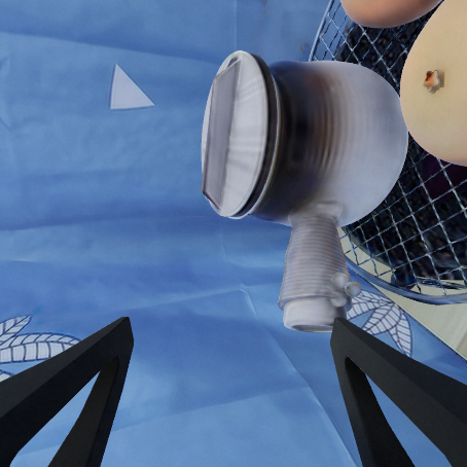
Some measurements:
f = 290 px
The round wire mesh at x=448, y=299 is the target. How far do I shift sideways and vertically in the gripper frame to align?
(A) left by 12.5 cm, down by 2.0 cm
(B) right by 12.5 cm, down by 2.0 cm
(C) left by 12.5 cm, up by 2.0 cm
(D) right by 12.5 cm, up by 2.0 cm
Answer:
B
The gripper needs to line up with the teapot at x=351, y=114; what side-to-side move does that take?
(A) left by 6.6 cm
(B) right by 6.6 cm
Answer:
B
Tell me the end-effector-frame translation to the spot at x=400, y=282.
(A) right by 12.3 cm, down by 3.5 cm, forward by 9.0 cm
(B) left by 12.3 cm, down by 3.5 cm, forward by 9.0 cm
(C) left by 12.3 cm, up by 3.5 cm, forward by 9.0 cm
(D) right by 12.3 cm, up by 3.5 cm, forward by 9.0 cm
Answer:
A
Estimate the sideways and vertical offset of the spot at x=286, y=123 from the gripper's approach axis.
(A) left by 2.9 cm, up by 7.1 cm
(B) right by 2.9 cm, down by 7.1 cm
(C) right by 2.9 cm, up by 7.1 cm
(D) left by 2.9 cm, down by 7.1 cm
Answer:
C
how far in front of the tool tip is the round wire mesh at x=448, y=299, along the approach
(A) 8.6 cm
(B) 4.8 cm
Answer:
B
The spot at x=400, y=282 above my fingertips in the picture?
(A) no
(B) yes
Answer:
B
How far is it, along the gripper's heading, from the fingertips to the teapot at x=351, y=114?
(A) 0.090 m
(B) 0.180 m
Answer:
A
